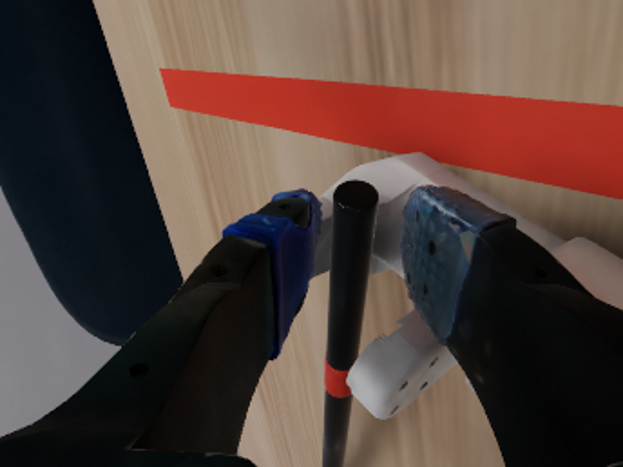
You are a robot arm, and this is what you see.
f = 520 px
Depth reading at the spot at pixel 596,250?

Estimated at 123 mm.

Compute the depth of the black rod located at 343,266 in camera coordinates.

143 mm, roughly.

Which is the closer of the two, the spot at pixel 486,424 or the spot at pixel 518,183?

The spot at pixel 518,183 is nearer.

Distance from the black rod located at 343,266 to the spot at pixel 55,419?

It comes to 100 mm.

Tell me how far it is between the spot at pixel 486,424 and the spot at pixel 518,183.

The distance is about 93 mm.

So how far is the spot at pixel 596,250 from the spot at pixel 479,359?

Around 48 mm, point to point.

